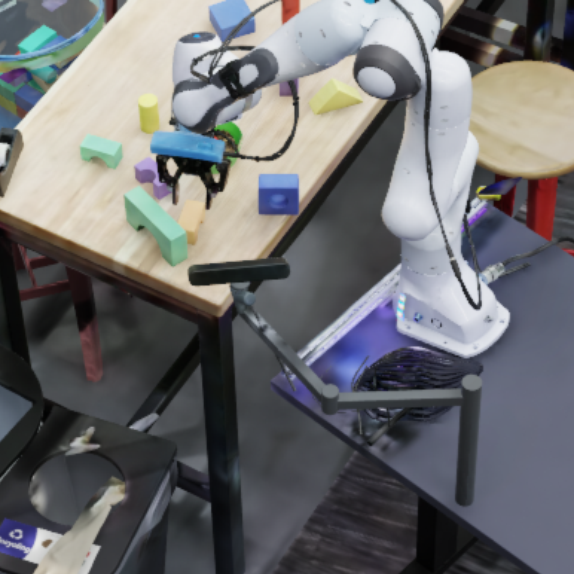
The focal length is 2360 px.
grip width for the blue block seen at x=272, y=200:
0.08 meters
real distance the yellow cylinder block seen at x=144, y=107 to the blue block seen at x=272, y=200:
0.33 meters
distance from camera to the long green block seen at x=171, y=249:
4.43 meters
